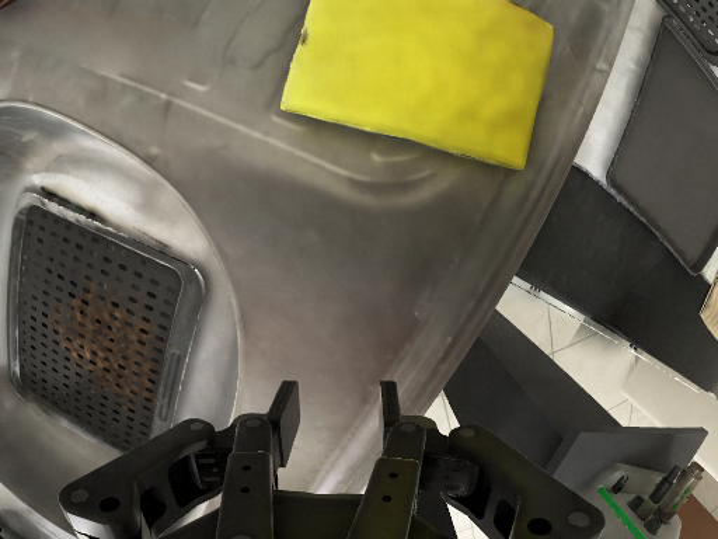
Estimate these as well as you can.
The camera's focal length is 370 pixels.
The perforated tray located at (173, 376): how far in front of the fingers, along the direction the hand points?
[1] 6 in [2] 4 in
1
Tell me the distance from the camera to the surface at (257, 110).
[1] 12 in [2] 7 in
2
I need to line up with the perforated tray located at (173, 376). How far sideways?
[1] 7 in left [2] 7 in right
1
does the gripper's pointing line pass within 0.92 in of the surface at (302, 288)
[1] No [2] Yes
1
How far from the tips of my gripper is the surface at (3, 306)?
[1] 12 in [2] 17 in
2
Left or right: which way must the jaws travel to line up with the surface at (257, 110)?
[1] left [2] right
1
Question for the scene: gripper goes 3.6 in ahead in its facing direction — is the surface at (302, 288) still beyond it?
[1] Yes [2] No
2
